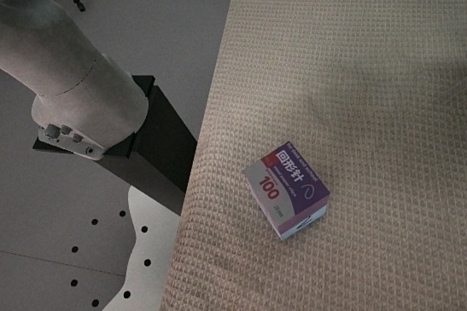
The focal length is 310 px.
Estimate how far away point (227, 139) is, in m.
0.50
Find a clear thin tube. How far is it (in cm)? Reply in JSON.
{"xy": [447, 94], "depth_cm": 43.4}
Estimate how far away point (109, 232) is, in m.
1.26
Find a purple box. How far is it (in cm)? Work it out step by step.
Pixel: (271, 181)
Opposite edges: (267, 155), (307, 217)
Size in the image = sqrt((307 - 267)^2 + (217 - 155)^2) = 74 px
Real size: about 8.1 cm
Depth = focal length * real size / size in the image = 310 * 8.1 / 74 = 33.9 cm
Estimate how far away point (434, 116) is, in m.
0.44
